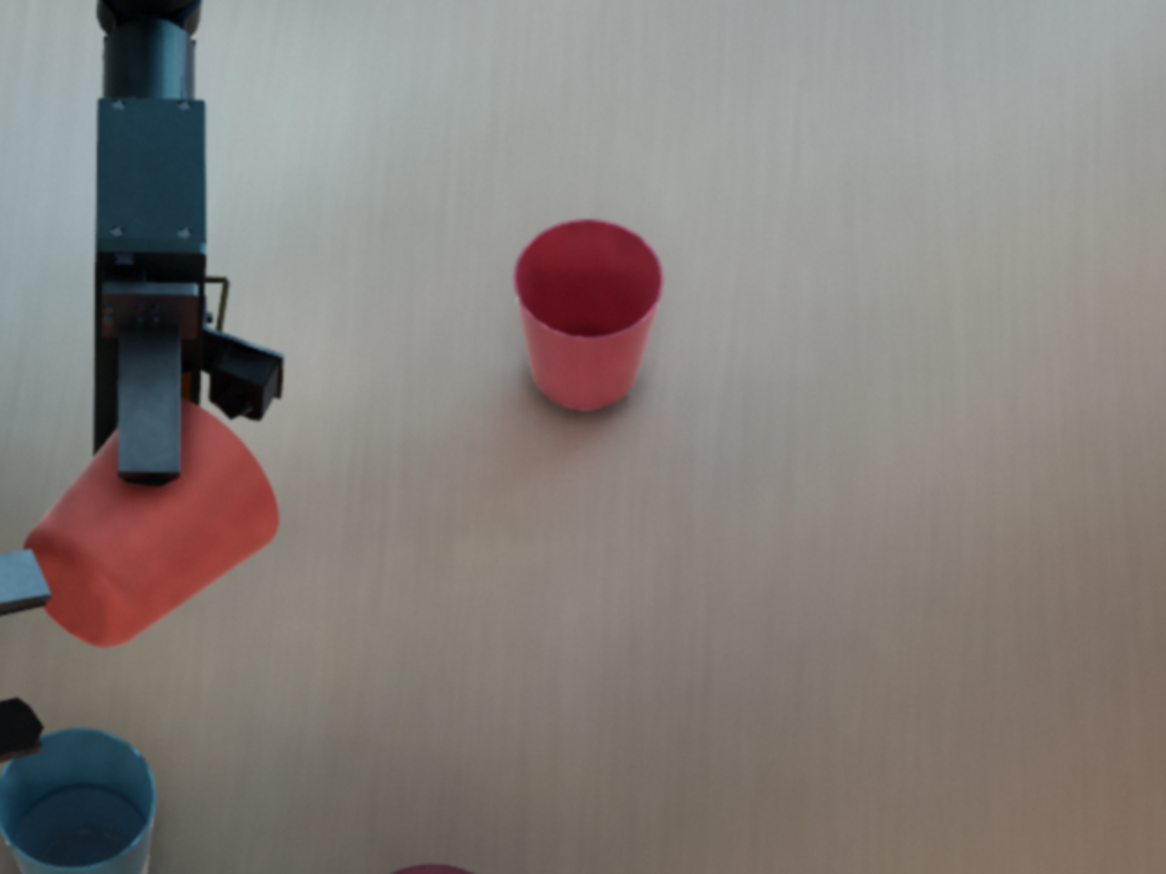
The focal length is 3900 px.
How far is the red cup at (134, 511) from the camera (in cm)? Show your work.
Actual size ~ 6.8 cm
Edge pixels: (95, 455), (193, 596)
Apparent size = sqrt((193 - 95)**2 + (596 - 455)**2) = 172 px
Distance = focal length * actual size / apparent size = 3900 * 6.8 / 172 = 154.2 cm
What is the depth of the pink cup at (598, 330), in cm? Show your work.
Actual size ~ 9.9 cm
Edge pixels: (576, 219), (613, 402)
Apparent size = sqrt((613 - 576)**2 + (402 - 219)**2) = 187 px
Distance = focal length * actual size / apparent size = 3900 * 9.9 / 187 = 206.5 cm
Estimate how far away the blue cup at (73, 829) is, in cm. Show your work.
Actual size ~ 7.7 cm
Edge pixels: (14, 859), (154, 789)
Apparent size = sqrt((154 - 14)**2 + (859 - 789)**2) = 157 px
Distance = focal length * actual size / apparent size = 3900 * 7.7 / 157 = 191.3 cm
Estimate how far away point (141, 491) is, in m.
1.51
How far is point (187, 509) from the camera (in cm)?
151.4
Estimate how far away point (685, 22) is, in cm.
220.2
